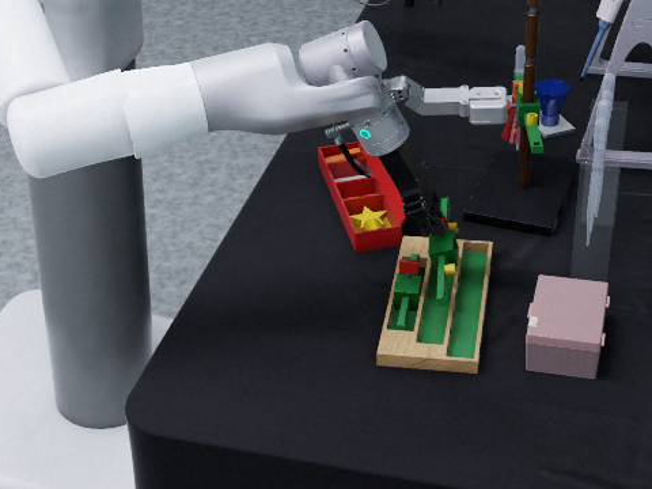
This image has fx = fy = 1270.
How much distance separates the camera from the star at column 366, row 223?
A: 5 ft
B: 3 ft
A: 5 ft
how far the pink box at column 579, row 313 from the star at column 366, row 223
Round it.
1 ft
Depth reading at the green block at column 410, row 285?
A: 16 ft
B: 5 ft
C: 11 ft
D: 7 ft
B: 5 ft
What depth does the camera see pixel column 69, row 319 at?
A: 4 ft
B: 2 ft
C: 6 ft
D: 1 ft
C: 6 ft
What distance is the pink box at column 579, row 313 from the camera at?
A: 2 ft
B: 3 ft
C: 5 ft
C: 5 ft
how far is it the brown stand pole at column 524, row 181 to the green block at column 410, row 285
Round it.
1 ft
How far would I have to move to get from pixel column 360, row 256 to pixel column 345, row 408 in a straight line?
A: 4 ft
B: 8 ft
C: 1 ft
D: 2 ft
C: 1 ft
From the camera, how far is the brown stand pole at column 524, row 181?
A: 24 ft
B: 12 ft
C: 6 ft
C: 6 ft
